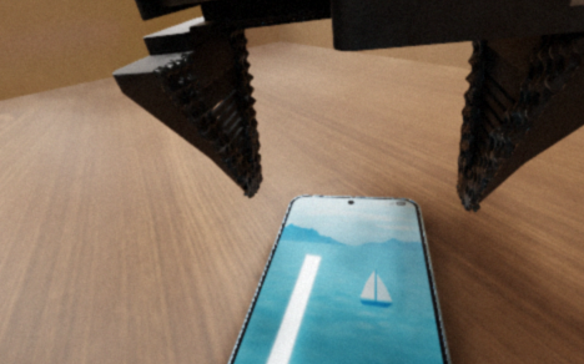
**From where this photo was taken, how far away is point (260,30)?
1) 72.2 centimeters
2) 42.2 centimeters**
1) 72.2 centimeters

**From where this photo was taken, how far away is point (215,14)?
1) 6.4 centimeters
2) 9.4 centimeters**
2) 9.4 centimeters

**From where this photo was taken, how far away is point (368,26)?
1) 4.2 centimeters
2) 6.1 centimeters
3) 2.8 centimeters
4) 1.9 centimeters**
2) 6.1 centimeters

**From where this photo was taken, how far away is point (221,131)?
1) 7.4 centimeters
2) 4.8 centimeters
3) 11.3 centimeters
4) 3.1 centimeters**
3) 11.3 centimeters

**From where this photo was taken, how far away is point (356,40)?
1) 9.4 centimeters
2) 14.0 centimeters
3) 6.3 centimeters
4) 4.3 centimeters**
3) 6.3 centimeters

